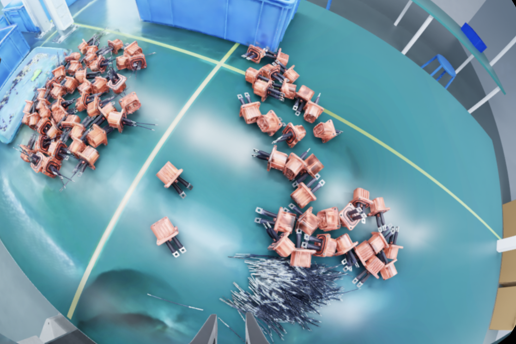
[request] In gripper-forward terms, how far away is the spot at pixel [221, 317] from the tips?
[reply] 16.4cm.
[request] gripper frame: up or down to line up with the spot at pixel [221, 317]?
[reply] In the gripper's frame, pointing straight at the spot at pixel [221, 317] requires the gripper to move down.
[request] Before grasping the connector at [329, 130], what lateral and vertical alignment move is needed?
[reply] 18.2cm right and 11.0cm up in the end effector's frame.
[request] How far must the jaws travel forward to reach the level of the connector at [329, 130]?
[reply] Around 32.0cm forward.
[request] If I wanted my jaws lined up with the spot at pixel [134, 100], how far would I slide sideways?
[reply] Roughly 20.3cm left for the spot at pixel [134, 100].
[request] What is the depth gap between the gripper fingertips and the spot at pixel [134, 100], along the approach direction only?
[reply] Roughly 31.6cm ahead of the tips.
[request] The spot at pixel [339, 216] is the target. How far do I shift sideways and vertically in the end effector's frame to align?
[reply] The in-plane displacement from the gripper axis to the spot at pixel [339, 216] amounts to 17.8cm right and 3.6cm down.
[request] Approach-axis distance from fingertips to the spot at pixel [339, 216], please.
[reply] Roughly 23.8cm ahead of the tips.
